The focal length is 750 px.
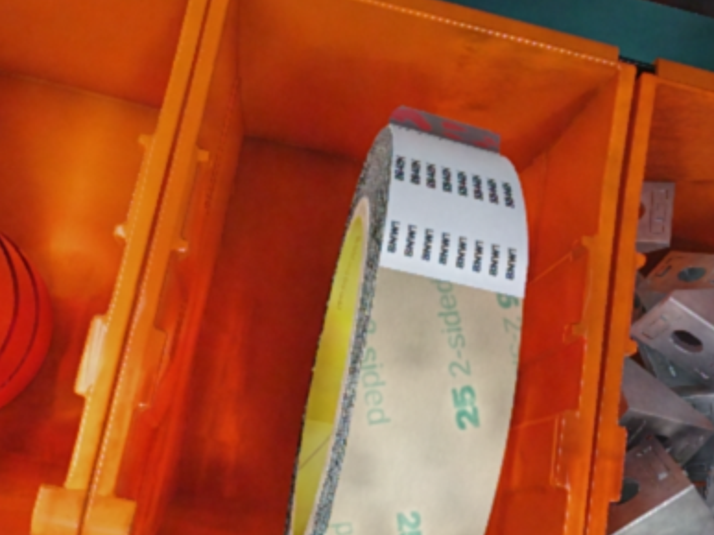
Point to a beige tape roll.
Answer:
(416, 462)

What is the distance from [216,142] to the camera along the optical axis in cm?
20.7

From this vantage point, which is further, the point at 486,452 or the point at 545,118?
the point at 545,118

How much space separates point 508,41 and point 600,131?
3.3 centimetres

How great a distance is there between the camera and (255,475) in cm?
22.3

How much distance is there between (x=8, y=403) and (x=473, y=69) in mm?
161

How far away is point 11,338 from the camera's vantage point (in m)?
0.188

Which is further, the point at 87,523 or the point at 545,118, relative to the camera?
the point at 545,118

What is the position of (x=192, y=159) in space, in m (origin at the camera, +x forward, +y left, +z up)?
(0.169, 0.036, 0.024)

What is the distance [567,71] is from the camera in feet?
0.637

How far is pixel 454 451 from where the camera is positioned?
0.390 feet

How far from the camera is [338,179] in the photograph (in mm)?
253

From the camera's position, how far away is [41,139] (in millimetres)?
240

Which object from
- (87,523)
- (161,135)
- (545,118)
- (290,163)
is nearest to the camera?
(87,523)

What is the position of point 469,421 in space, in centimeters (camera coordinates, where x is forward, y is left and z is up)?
(11.9, -1.8, -2.5)

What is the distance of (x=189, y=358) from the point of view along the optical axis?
0.220m

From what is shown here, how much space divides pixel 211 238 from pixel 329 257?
40 mm
